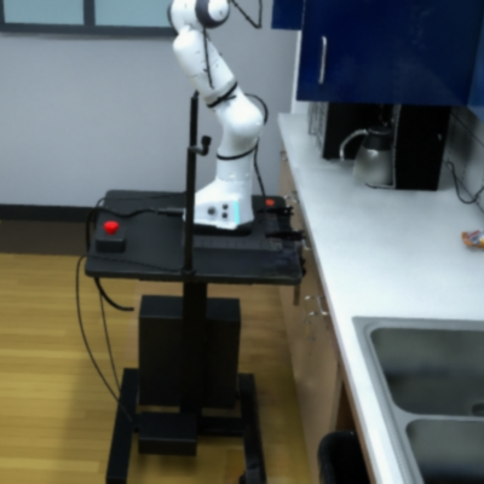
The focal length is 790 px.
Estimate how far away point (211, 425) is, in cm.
286.5
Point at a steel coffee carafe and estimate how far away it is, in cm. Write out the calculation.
Position in the image: (370, 162)
Edges: (366, 129), (366, 183)
Size in pixels = 183 - 129 = 54 px
Real size ~ 20.0 cm
Distance = focal length * real size / size in pixels = 790 * 20.0 / 54 = 292.6 cm
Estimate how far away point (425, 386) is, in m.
2.046
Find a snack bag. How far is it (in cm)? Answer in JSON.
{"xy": [482, 237], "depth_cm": 247.9}
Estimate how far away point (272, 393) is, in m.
3.189
